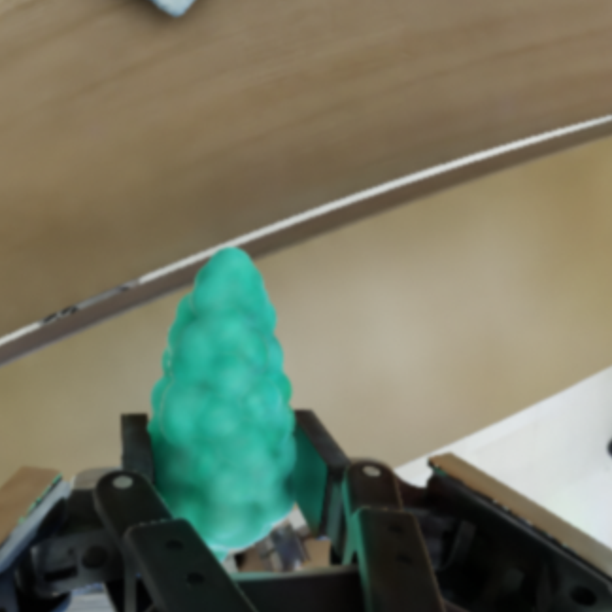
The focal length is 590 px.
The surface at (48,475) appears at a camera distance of 4 in.
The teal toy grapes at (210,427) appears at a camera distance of 5 in.
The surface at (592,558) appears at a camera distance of 4 in.
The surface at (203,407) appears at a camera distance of 5 in.
